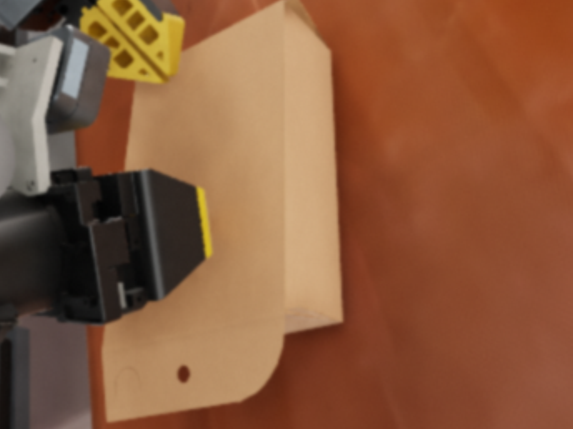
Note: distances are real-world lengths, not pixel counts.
The estimated distance from point [423, 140] to point [473, 167] is three centimetres.
Relative to the camera, point [423, 140] sits at a depth of thirty-six centimetres.
Point [520, 280] sits thirty-one centimetres from the camera.
Along the camera's viewing axis, point [473, 167] is thirty-four centimetres out.
The 3D distance between point [110, 418] and point [405, 378] comes to sixteen centimetres.
The range from the camera to point [110, 418] is thirty-six centimetres.
From the lens, point [298, 401] is about thirty-five centimetres away.
